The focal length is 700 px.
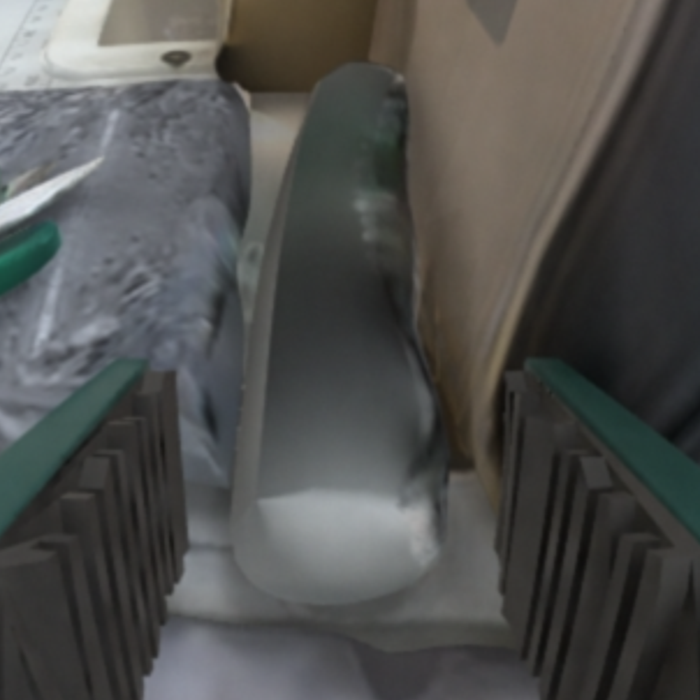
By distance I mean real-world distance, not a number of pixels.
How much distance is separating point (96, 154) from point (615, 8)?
112 mm

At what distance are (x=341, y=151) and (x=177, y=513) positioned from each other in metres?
0.072

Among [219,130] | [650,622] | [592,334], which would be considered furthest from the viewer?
[219,130]

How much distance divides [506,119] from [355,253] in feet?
0.095

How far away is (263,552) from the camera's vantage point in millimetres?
79

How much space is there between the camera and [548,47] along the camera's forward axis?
3.04 inches

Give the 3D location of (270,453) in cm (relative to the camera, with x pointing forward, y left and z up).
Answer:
(8.4, 1.0, -1.3)

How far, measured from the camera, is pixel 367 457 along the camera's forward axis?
3.14 inches

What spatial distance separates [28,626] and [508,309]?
72mm

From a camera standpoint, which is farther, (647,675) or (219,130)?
(219,130)

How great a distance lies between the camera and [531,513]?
2.42 inches

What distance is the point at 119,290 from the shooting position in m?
0.114

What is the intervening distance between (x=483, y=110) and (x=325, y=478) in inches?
2.36

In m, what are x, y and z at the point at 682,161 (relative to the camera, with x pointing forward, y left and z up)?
(0.056, -0.030, 0.017)

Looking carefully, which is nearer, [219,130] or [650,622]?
[650,622]

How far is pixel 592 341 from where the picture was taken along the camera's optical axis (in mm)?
73

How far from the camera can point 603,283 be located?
0.070 meters

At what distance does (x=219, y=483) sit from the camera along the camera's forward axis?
0.312 ft

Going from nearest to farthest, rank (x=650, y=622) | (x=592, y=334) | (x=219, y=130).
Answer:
(x=650, y=622)
(x=592, y=334)
(x=219, y=130)

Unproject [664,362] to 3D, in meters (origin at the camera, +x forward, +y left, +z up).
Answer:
(0.062, -0.030, -0.001)

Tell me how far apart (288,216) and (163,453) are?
5.6 centimetres

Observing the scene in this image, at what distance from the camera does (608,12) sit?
0.206ft
